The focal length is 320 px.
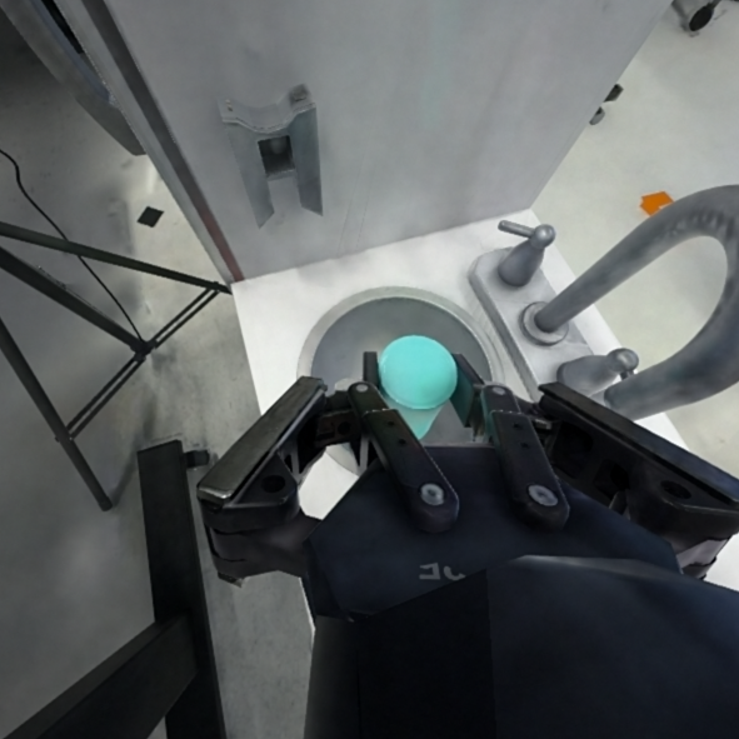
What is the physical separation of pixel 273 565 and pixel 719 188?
0.211 meters

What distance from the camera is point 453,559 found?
67 mm

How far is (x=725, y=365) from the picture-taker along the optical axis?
11.7cm

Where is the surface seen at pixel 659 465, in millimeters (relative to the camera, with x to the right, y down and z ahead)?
(80, 26, 91)

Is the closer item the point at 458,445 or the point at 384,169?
the point at 458,445

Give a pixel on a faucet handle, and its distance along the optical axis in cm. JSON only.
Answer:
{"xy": [515, 264], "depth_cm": 25.5}

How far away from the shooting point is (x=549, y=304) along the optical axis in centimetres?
23.7

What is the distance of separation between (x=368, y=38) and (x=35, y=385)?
0.571 metres

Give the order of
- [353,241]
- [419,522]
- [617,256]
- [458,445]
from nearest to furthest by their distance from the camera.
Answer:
[419,522]
[458,445]
[617,256]
[353,241]

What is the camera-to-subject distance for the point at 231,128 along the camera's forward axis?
5.74 inches

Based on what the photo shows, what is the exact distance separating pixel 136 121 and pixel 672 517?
0.823 feet

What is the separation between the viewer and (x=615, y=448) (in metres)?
0.102

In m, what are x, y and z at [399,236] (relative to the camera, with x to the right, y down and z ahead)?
(0.027, -0.123, 0.294)

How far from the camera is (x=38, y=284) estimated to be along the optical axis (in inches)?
16.44

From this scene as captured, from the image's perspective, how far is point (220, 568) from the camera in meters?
0.082

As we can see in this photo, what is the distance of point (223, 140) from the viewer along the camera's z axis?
0.546 feet

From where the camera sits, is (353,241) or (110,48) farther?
(353,241)

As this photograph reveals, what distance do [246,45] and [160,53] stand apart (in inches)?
1.40
